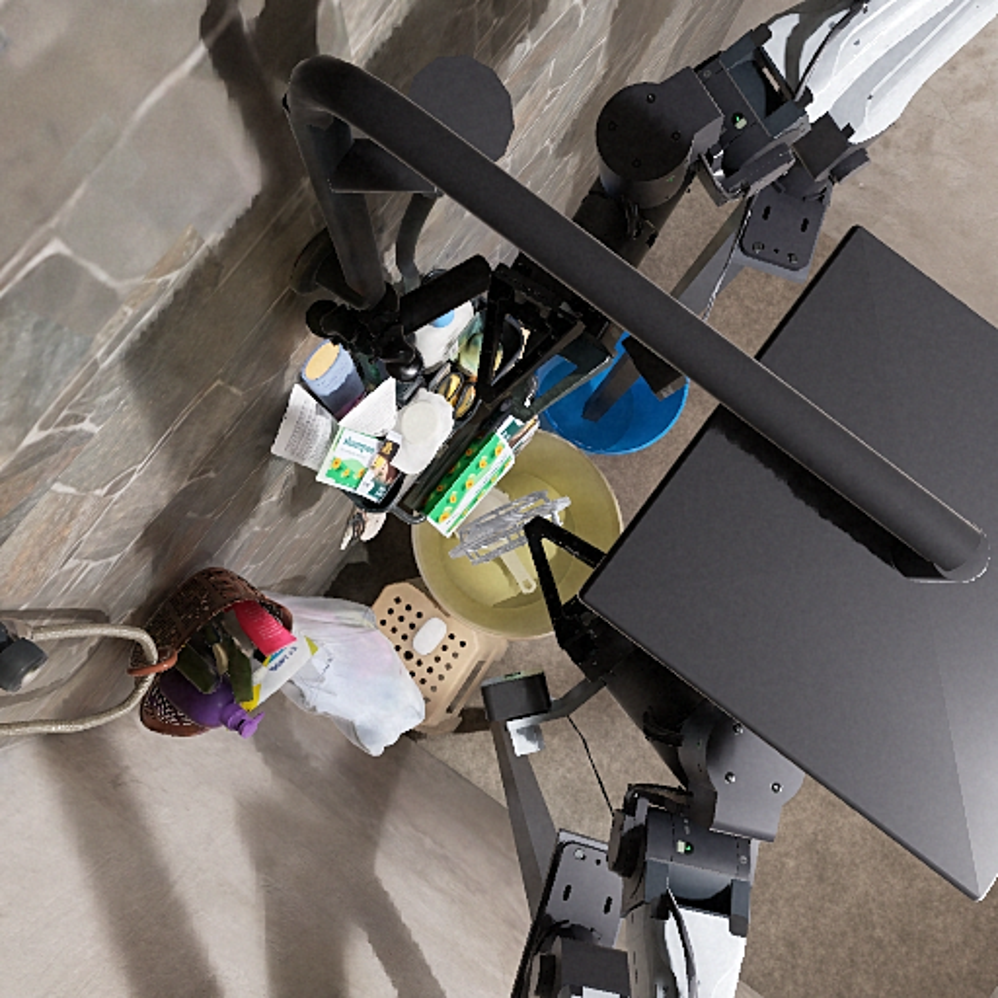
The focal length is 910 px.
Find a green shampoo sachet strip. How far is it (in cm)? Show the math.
Pixel: (490, 460)
Endpoints: (427, 519), (498, 433)
Apparent size = √((498 − 427)² + (519 − 433)²) = 112 px
Actual size ≈ 14.0 cm
Depth = focal length × actual size / apparent size = 910 × 14.0 / 112 = 113.8 cm
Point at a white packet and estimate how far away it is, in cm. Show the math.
Pixel: (299, 439)
Endpoints: (295, 461), (318, 403)
Apparent size = √((318 − 295)² + (461 − 403)²) = 62 px
Actual size ≈ 6.6 cm
Depth = focal length × actual size / apparent size = 910 × 6.6 / 62 = 96.9 cm
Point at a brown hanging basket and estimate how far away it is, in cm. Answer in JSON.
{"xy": [184, 593], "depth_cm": 101.8}
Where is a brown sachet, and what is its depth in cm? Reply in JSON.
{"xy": [375, 484], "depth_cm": 107.1}
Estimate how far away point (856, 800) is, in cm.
40.9
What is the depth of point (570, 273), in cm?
38.0
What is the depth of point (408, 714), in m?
1.378
